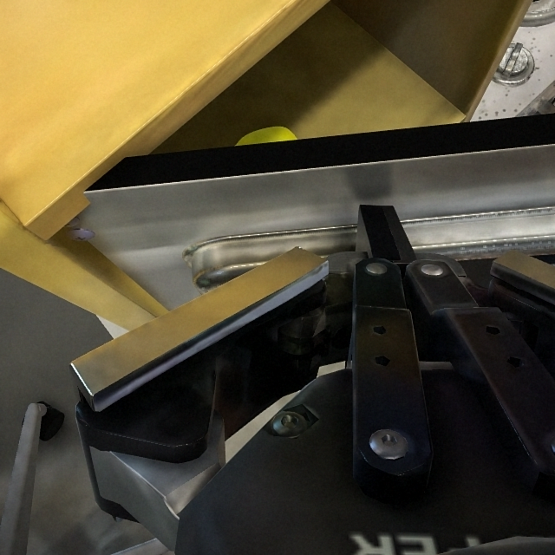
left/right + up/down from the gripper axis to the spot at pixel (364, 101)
To line the gripper up with the spot at pixel (364, 101) in its own frame, it should move 33 mm to the right and 32 mm down.
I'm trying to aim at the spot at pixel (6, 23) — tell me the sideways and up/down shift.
The offset is 104 mm to the left and 56 mm up.
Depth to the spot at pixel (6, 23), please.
It's roughly 155 mm from the lens.
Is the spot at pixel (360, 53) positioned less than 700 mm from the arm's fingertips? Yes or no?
yes
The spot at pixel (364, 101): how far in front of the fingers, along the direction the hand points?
281 mm more.
